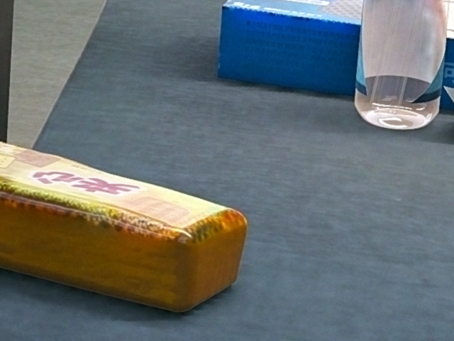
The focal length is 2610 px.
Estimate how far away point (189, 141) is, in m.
1.68
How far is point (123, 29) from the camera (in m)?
1.89
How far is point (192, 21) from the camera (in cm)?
192.7
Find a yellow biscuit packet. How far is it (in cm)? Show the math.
Pixel: (62, 195)
Opposite edges: (97, 292), (126, 178)
Apparent span = √((126 − 97)² + (292 − 178)²) = 118 px
Physical span ≈ 6.8 cm
Distance from the camera = focal length × physical span / apparent span = 2610 × 6.8 / 118 = 150.4 cm
